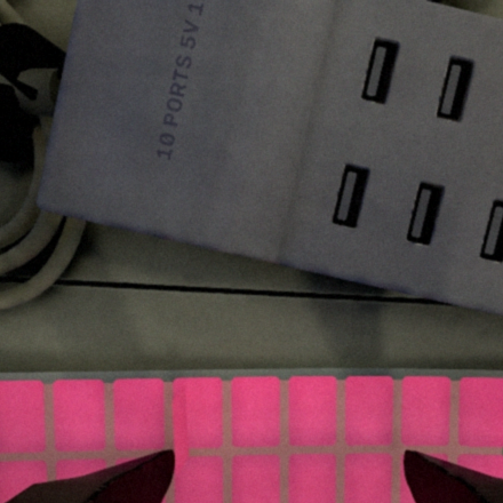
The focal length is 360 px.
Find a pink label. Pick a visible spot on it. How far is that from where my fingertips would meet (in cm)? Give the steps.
Where the fingertips would meet: at (289, 460), depth ≈ 9.4 cm
Pink label: at (182, 445), depth ≈ 9.1 cm
Forward = object depth - fingertip depth = 9.1 - 9.4 = -0.3 cm
Right of the fingertips ≈ -2.7 cm
Down from the fingertips ≈ -0.5 cm
Distance = √(forward² + right² + down²) = √((-0.3)² + (-2.7)² + (-0.5)²) = 2.8 cm
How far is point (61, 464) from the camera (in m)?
0.094
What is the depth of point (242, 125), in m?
0.066
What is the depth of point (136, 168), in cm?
6.4
